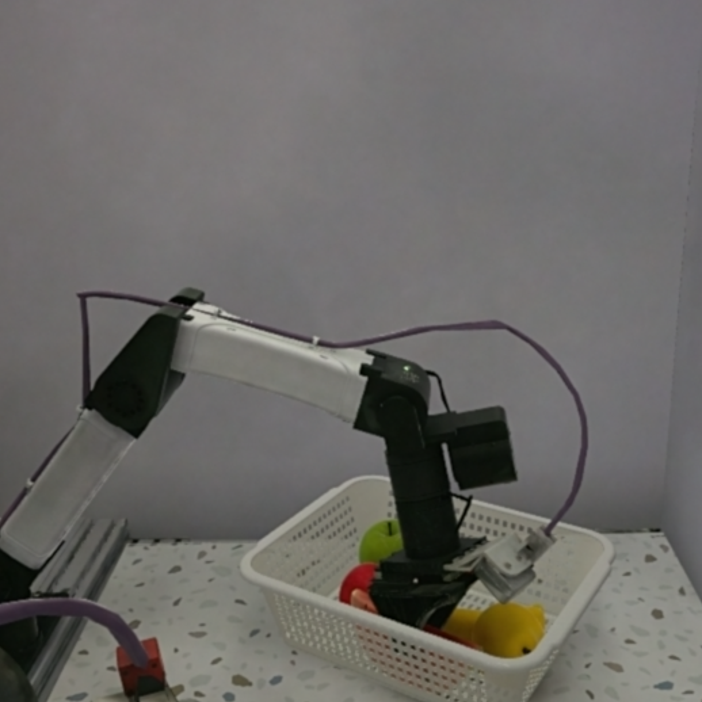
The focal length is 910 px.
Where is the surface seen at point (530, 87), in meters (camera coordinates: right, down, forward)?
(0.214, -0.314, 1.067)

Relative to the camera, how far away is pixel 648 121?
3.517 feet

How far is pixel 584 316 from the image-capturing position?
1154 millimetres

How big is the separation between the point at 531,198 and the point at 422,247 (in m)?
0.148

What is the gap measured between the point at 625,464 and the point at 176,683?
0.640 meters

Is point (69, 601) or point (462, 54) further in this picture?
point (462, 54)

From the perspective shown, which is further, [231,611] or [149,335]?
[231,611]

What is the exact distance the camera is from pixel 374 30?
1.057 metres

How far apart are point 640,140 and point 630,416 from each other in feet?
1.186

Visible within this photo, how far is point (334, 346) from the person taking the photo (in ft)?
2.788

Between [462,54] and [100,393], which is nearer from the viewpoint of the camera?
[100,393]

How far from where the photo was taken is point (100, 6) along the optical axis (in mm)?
1068

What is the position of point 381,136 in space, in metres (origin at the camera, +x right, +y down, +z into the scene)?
(0.037, -0.261, 1.096)

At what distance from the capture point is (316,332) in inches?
46.51

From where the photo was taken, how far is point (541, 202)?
3.644ft

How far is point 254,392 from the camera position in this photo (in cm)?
121.3

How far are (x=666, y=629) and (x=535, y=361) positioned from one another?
36.1 cm

